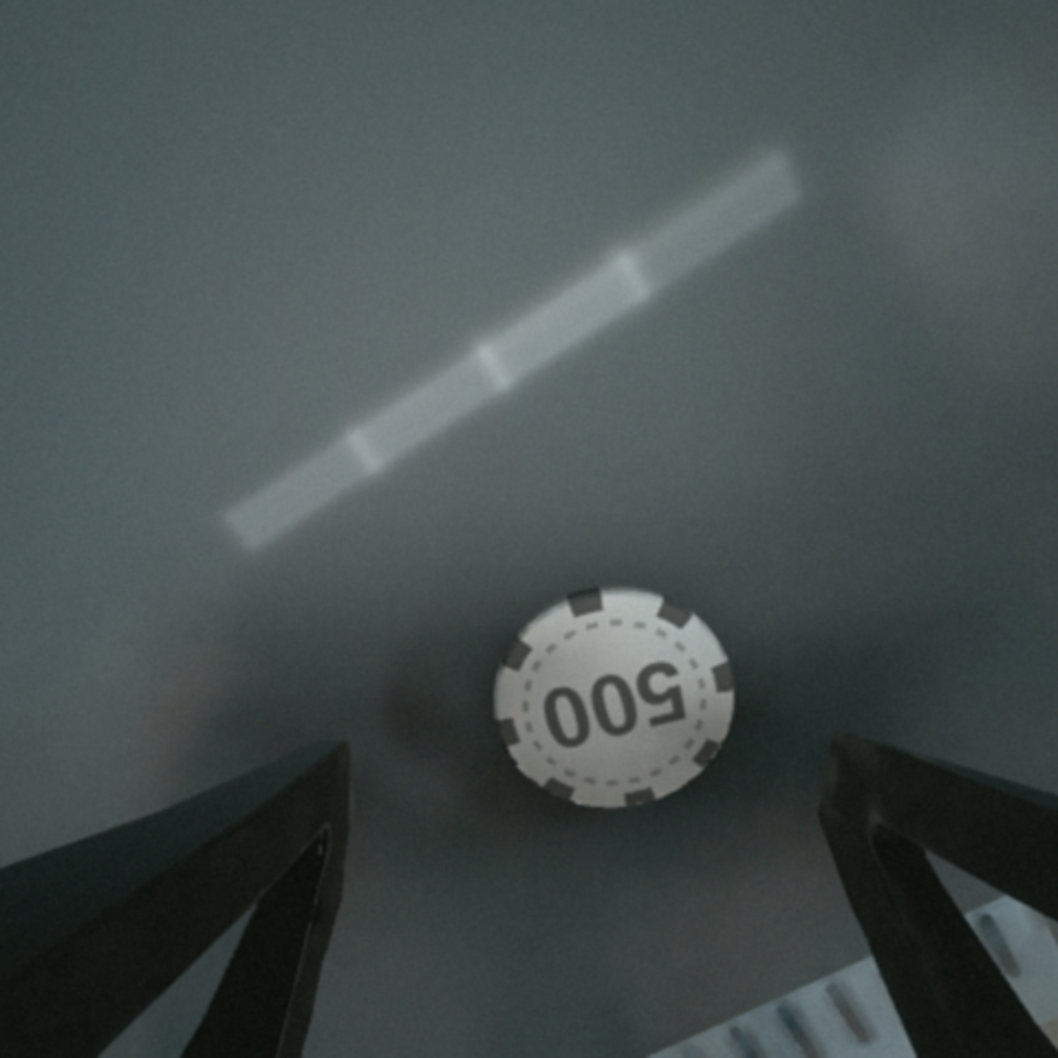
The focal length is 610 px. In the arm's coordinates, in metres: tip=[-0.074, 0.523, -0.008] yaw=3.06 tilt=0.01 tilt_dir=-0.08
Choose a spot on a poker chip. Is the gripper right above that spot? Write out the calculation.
Poker chip: pixel (644, 682)
Going straight down, the gripper lands at: (582, 735)
Error right in the picture: about 0.010 m
Error up in the picture: about 0.010 m
Picture right, in the arm's axes = (cos(yaw), sin(yaw)) = (cos(3.06), sin(3.06)) = (-0.997, 0.082)
Picture up, in the arm's axes = (-sin(yaw), cos(yaw)) = (-0.082, -0.997)
Move = error right * picture right + error up * picture up = 0.010 * (-0.997, 0.082) + 0.010 * (-0.082, -0.997) = (-0.011, -0.009) m
Target = tip + move = (-0.074, 0.523) + (-0.011, -0.009) = (-0.085, 0.514) m
Length of the move = sqrt((-0.011)^2 + (-0.009)^2) = 0.014 m
Lined up (within 0.02 m)? 0.014 < 0.02, so yes
